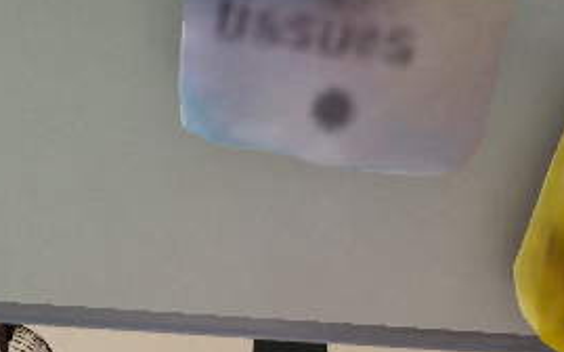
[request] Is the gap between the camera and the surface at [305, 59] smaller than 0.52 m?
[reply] yes
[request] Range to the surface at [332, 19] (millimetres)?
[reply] 332
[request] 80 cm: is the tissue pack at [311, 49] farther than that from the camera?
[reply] no
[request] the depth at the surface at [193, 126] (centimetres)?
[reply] 35
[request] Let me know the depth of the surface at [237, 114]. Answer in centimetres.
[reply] 34
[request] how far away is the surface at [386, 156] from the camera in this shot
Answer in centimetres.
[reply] 35
